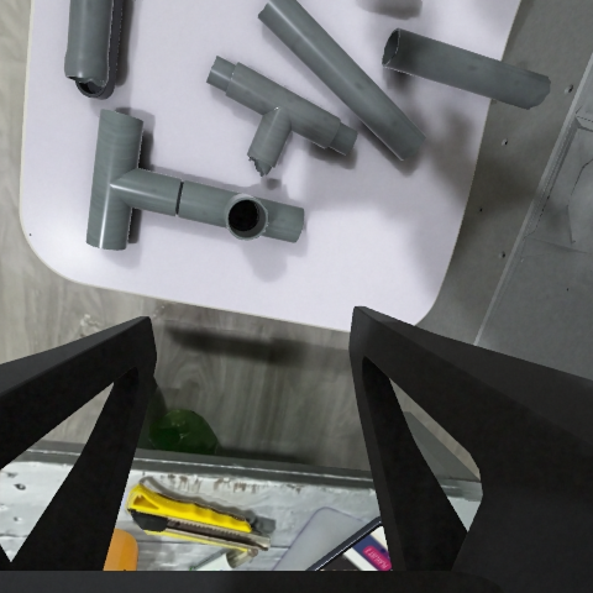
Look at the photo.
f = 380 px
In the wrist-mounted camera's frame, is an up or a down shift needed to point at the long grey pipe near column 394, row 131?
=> Up.
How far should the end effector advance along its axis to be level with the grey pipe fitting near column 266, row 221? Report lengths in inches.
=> 7.3 inches.
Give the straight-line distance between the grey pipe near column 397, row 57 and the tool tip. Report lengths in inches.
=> 11.8 inches.
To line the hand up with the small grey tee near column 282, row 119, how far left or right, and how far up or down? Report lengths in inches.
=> 0.6 inches to the right, 1.4 inches up.
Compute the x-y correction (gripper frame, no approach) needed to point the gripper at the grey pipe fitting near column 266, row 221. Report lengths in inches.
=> 0.1 inches to the right, 1.2 inches down.
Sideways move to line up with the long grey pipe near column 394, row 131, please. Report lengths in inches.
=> 4.3 inches to the right.
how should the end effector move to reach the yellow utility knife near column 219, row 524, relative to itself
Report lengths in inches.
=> 1.8 inches to the left, 12.6 inches down, 5.3 inches forward.
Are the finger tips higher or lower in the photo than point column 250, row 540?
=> Higher.
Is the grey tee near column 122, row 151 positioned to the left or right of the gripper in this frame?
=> Left.
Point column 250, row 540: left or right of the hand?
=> Left.
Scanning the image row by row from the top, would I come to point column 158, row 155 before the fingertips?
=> Yes.
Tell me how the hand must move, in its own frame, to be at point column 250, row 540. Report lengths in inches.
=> 0.6 inches to the left, 13.7 inches down, 5.3 inches forward.
